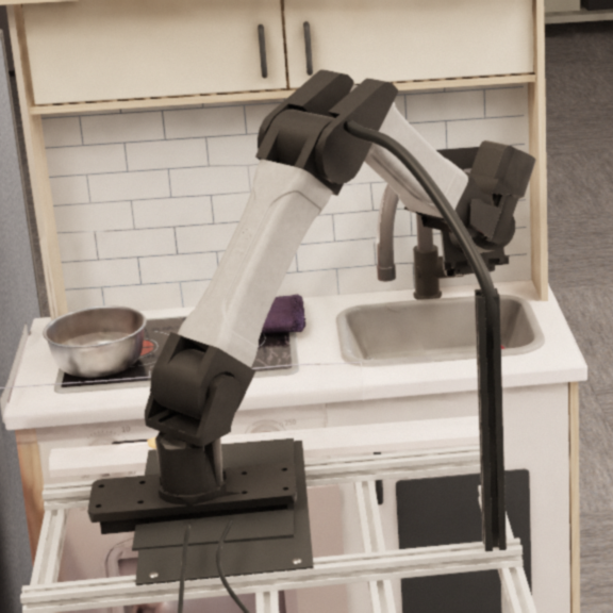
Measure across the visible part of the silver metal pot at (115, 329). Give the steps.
Physical span ≈ 10.7 cm
Opposite edges: (49, 346), (143, 336)
Span in the image = √((143 - 49)² + (346 - 336)²) = 95 px
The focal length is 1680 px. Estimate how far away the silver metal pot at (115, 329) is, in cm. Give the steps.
Distance = focal length · physical span / span in the image = 1680 · 10.7 / 95 = 189.2 cm
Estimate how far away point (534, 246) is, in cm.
214.8
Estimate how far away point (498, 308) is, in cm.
147.6
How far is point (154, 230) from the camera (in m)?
2.10
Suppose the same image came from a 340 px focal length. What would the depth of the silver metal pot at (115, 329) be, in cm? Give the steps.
Distance = focal length · physical span / span in the image = 340 · 10.7 / 95 = 38.3 cm
